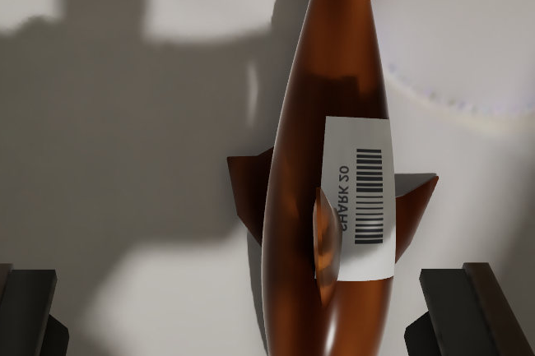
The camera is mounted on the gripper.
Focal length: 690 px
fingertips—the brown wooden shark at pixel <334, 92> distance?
2.7 inches
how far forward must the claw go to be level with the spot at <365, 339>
0.9 inches
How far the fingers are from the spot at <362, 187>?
2.4 inches
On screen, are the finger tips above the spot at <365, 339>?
yes
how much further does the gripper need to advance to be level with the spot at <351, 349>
0.8 inches
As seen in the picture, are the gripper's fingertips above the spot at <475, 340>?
yes
